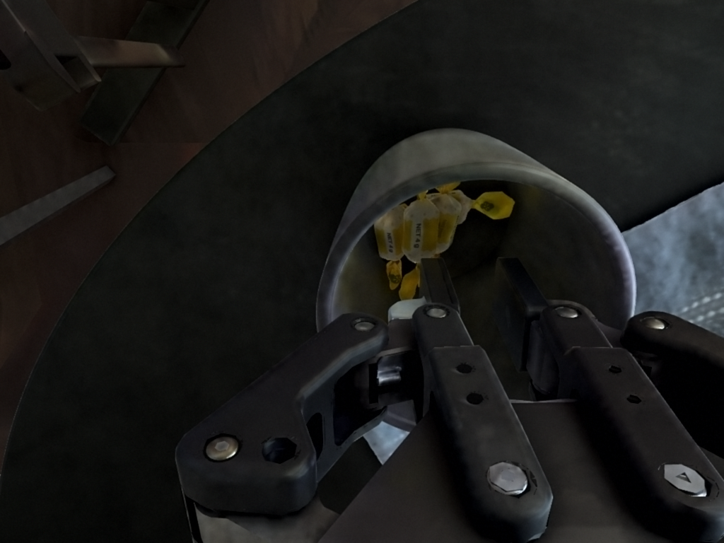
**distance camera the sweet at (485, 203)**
0.218m

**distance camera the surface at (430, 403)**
0.104m

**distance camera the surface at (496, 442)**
0.079m

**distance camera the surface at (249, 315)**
0.264m

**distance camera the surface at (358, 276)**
0.203m

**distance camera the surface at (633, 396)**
0.090m

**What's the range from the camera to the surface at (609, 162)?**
0.231m

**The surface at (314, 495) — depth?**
0.086m

